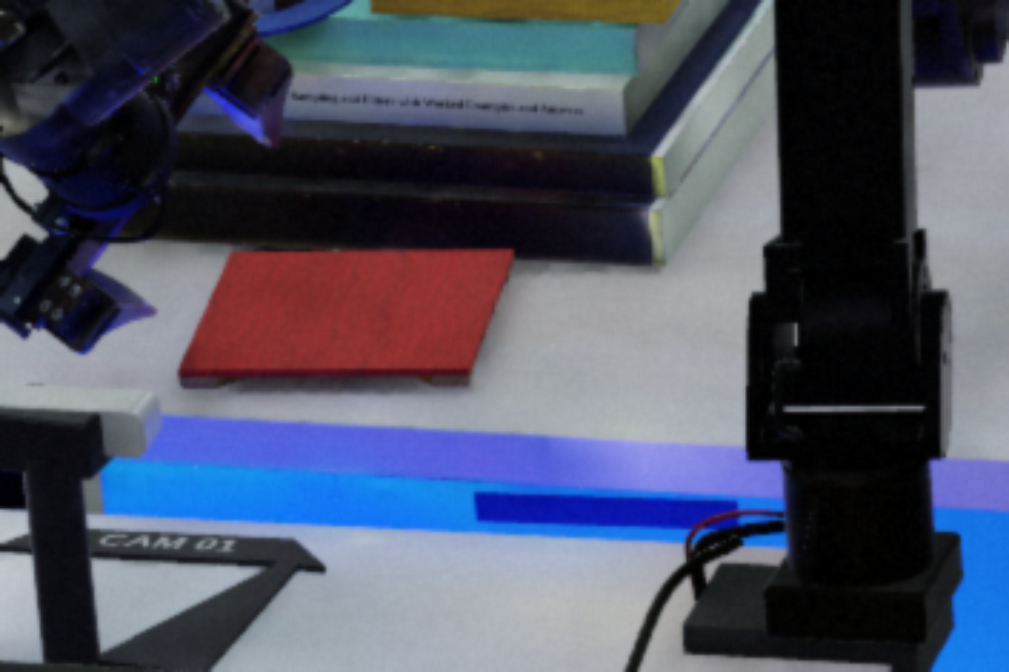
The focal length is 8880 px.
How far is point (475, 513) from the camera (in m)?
3.96
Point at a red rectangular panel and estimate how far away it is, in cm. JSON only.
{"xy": [290, 295], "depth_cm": 397.5}
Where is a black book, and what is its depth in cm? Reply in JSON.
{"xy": [441, 150], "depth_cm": 402.8}
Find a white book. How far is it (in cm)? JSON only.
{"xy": [367, 90], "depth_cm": 405.0}
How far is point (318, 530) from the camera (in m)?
3.77
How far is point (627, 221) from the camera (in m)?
4.00
